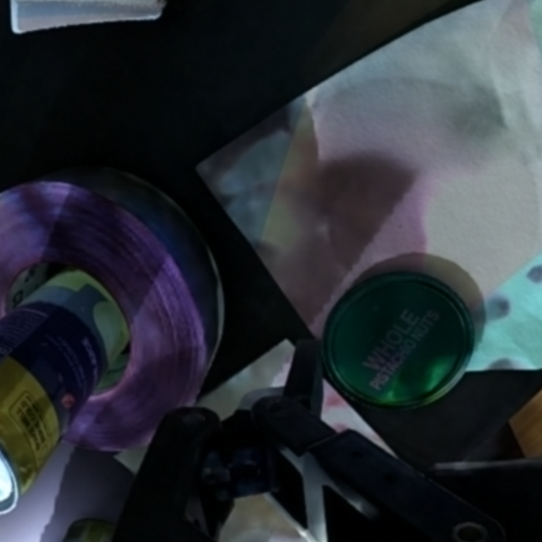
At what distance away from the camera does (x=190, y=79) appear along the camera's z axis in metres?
0.244

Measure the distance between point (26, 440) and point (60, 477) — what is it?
8.94 inches

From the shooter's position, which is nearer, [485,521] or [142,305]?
[485,521]

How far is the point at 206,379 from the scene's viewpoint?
0.303 m

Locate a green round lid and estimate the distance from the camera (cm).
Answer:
[404,361], 27.7 cm

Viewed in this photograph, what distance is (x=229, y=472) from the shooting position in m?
0.113

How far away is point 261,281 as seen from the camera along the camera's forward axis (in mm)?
277

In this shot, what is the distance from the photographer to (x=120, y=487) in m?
0.348

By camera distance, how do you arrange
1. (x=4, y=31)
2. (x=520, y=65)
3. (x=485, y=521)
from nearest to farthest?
(x=485, y=521)
(x=520, y=65)
(x=4, y=31)

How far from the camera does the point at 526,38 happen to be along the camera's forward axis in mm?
209

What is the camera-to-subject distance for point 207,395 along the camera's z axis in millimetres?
305

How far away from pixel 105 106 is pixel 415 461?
28.8 cm

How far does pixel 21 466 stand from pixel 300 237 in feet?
0.570

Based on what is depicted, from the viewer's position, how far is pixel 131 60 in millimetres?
244

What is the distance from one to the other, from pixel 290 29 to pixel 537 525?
232mm

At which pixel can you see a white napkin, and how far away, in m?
(507, 182), 0.241 m

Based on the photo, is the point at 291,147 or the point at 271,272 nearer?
the point at 291,147

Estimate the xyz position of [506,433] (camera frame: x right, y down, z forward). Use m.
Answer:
(0.328, 0.237, 0.636)

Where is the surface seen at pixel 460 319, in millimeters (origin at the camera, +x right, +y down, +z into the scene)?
(104, 27, 265)
